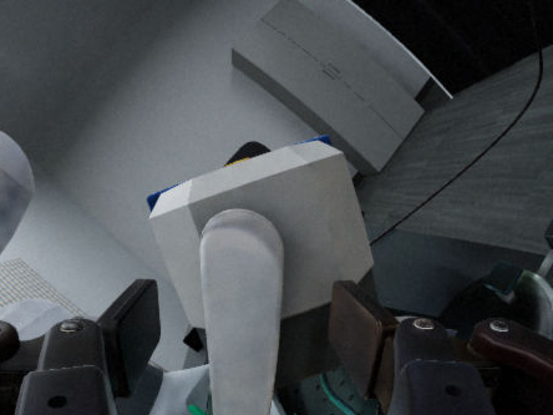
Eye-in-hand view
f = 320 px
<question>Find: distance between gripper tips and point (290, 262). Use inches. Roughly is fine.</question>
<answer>1 inch</answer>
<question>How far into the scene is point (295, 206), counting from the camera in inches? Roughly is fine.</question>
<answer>5 inches</answer>
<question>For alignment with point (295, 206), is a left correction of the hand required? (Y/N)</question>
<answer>N</answer>
